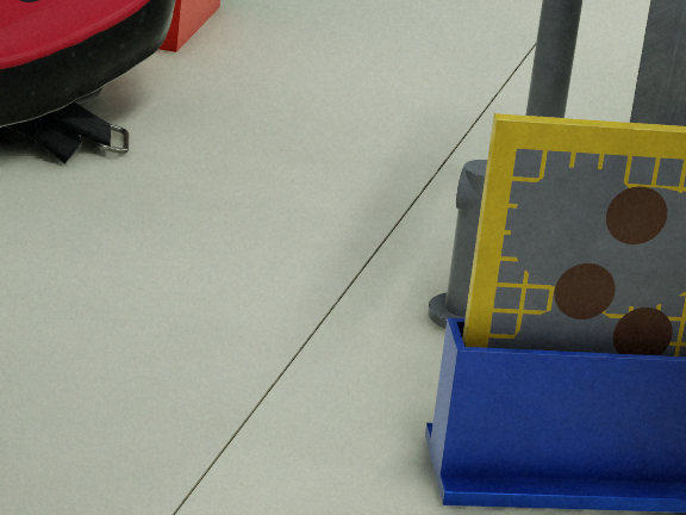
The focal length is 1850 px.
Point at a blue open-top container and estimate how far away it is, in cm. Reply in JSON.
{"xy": [567, 405], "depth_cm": 66.0}
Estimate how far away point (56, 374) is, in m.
0.709
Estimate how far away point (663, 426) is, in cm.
66.9
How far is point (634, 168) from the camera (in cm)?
63.7
